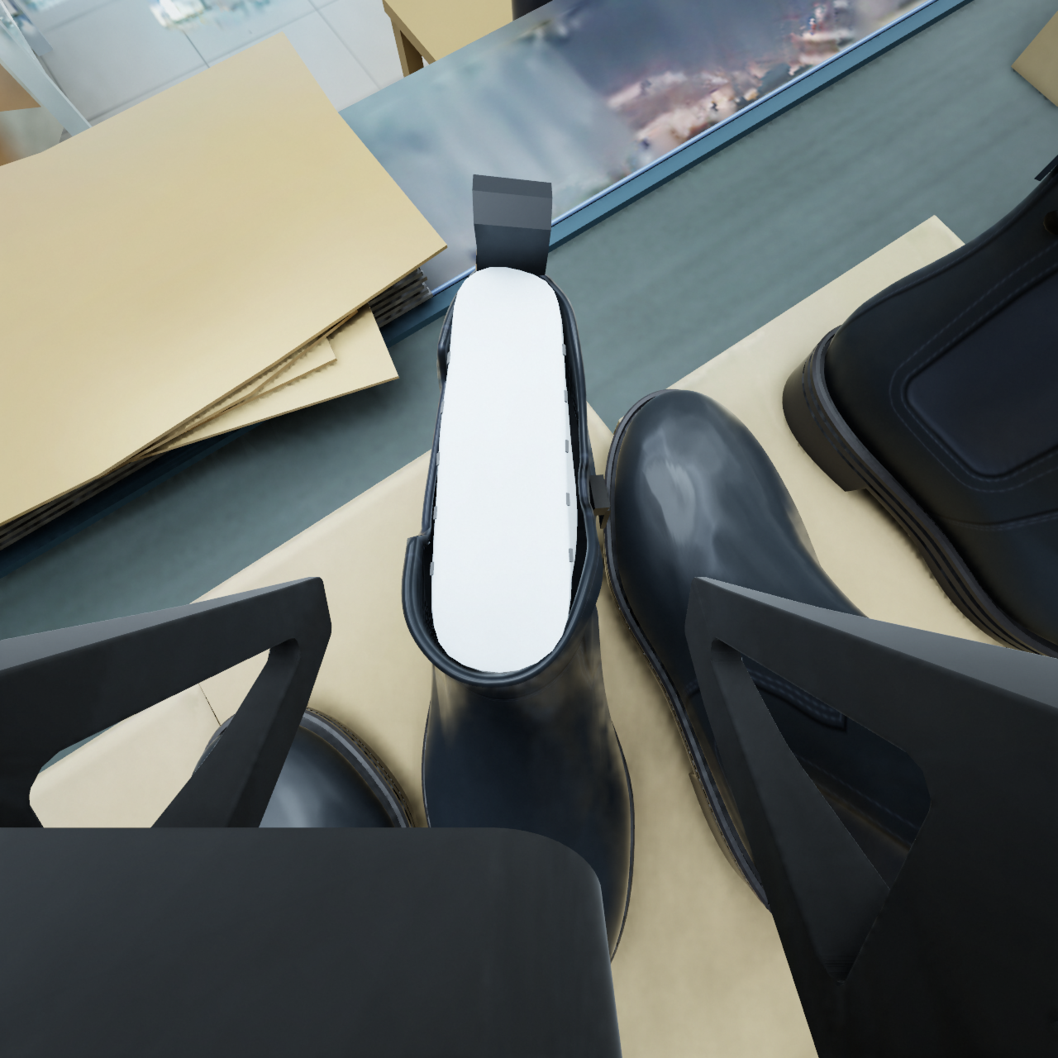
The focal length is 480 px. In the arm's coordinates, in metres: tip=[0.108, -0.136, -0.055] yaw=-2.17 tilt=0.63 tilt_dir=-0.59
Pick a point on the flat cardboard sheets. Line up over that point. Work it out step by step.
Flat cardboard sheets: pixel (178, 321)
Spot straight below the gripper: (509, 606)
Gap right in the picture ≈ -0.244 m
Gap up in the picture ≈ 0.211 m
Picture right, in the arm's axes = (cos(yaw), sin(yaw)) = (cos(-2.17), sin(-2.17)) = (-0.564, -0.826)
Picture up, in the arm's axes = (-sin(yaw), cos(yaw)) = (0.826, -0.564)
Move = gap right · picture right + gap up · picture up = -0.244 · (-0.564, -0.826) + 0.211 · (0.826, -0.564) = (0.312, 0.083) m
New position = tip + move = (0.108, -0.136) + (0.312, 0.083) = (0.420, -0.053) m
Distance to move = √(0.312² + 0.083²) = 0.323 m
Lined up before the move (within 0.02 m)? 0.323 ≥ 0.02, so no
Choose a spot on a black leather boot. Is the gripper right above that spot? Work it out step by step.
Black leather boot: pixel (510, 391)
Spot straight below the gripper: (509, 606)
Gap right in the picture ≈ 0.001 m
Gap up in the picture ≈ 0.050 m
Picture right, in the arm's axes = (cos(yaw), sin(yaw)) = (cos(-2.17), sin(-2.17)) = (-0.564, -0.826)
Picture up, in the arm's axes = (-sin(yaw), cos(yaw)) = (0.826, -0.564)
Move = gap right · picture right + gap up · picture up = 0.001 · (-0.564, -0.826) + 0.050 · (0.826, -0.564) = (0.041, -0.029) m
New position = tip + move = (0.108, -0.136) + (0.041, -0.029) = (0.149, -0.165) m
Distance to move = √(0.041² + (-0.029)²) = 0.050 m
Lined up (within 0.02 m)? 0.050 ≥ 0.02, so no
